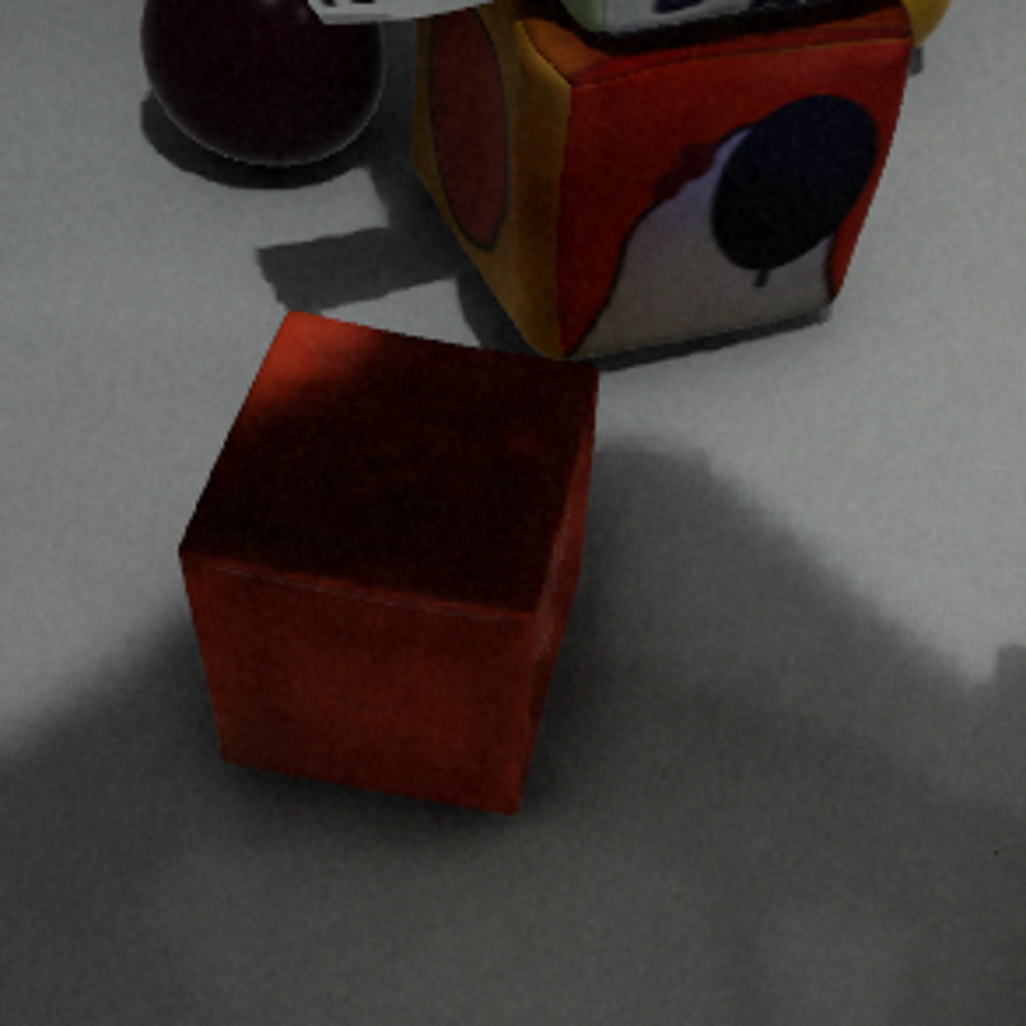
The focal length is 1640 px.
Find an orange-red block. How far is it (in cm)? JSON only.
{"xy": [411, 513], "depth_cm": 25.3}
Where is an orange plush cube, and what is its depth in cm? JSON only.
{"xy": [597, 138], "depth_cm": 30.2}
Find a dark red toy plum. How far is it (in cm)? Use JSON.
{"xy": [225, 50], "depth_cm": 35.1}
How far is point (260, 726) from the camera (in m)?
0.273
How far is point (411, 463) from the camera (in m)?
0.258
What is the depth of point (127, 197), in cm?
37.0
